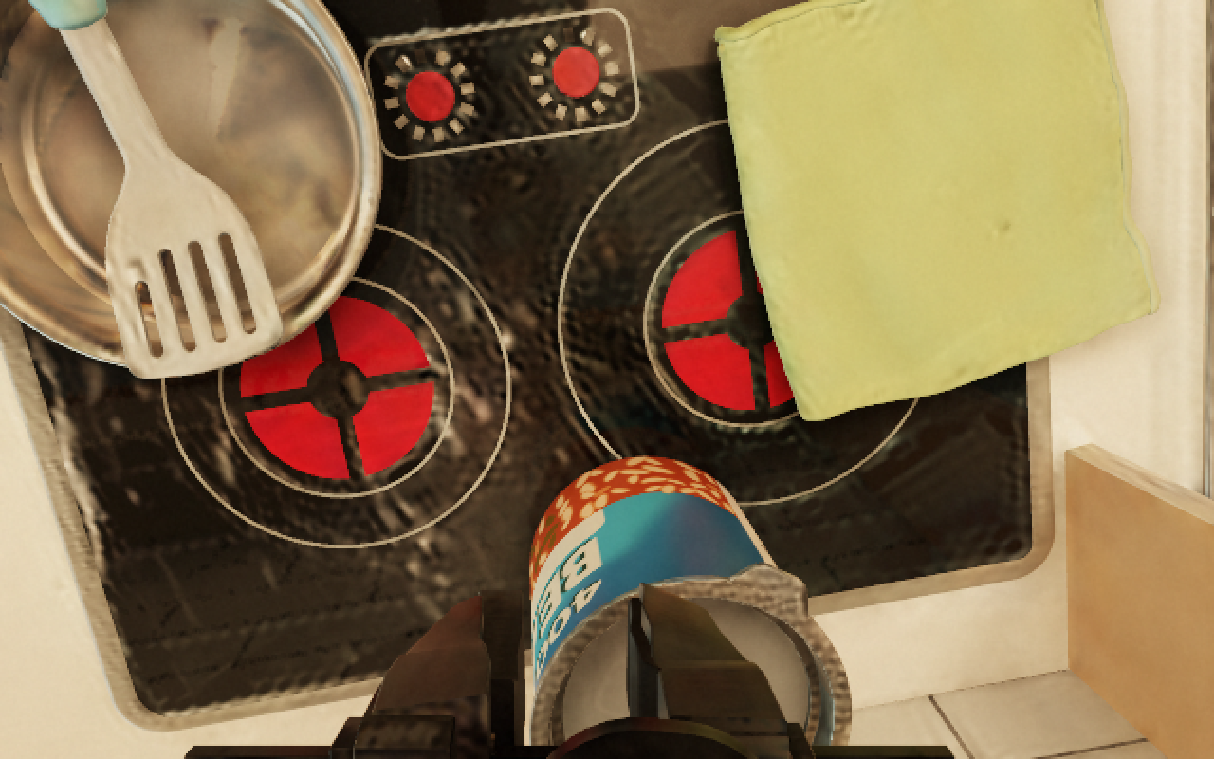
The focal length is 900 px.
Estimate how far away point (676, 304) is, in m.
0.243
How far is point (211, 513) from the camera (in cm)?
24.5
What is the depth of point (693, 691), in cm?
11.3
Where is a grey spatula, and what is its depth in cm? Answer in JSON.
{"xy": [156, 181], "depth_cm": 20.1}
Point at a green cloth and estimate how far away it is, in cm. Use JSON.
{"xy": [949, 228], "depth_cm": 23.7}
